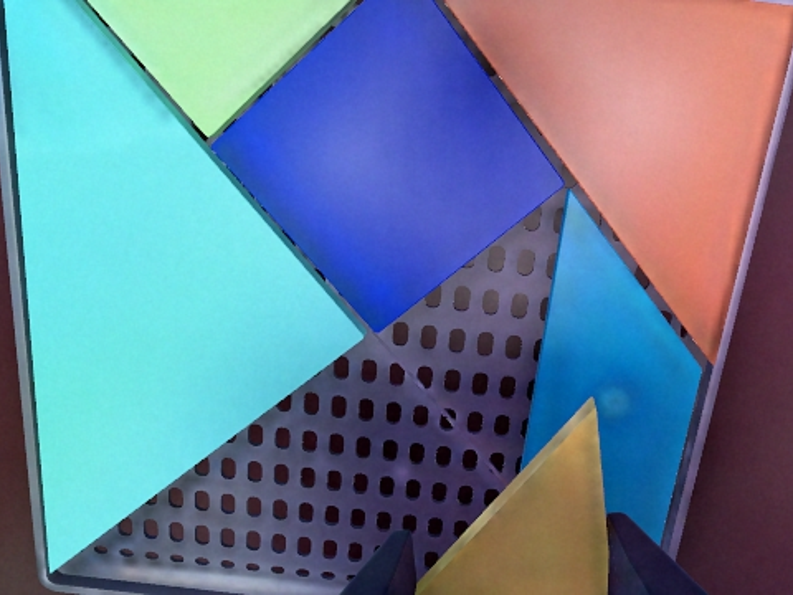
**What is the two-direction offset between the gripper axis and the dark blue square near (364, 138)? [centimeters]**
Left 2.7 cm, up 6.3 cm

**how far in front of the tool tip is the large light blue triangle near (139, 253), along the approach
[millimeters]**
36 mm

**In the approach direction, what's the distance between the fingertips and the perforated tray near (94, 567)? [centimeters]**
3.2 cm

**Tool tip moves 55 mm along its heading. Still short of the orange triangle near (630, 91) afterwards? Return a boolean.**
False

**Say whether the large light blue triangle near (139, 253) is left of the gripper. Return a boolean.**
True

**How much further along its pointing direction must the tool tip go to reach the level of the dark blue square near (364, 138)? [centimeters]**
3.8 cm

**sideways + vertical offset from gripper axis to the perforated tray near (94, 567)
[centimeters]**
Left 9.8 cm, down 3.7 cm

